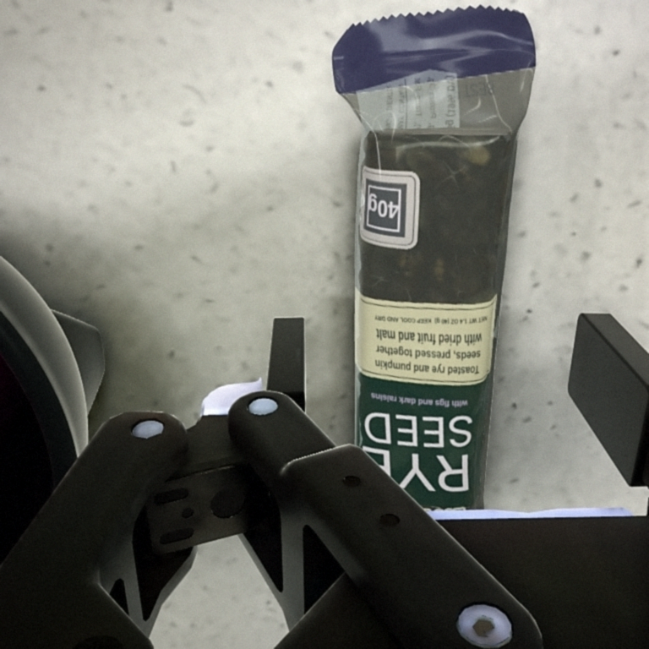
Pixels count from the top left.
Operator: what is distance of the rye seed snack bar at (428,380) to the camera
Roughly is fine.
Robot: 19 cm
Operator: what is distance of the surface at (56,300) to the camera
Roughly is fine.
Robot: 21 cm
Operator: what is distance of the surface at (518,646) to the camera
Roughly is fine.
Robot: 7 cm
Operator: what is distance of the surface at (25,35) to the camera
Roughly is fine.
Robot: 18 cm
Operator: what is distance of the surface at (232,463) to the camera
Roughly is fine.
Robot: 12 cm
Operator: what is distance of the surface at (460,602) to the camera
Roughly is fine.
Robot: 8 cm
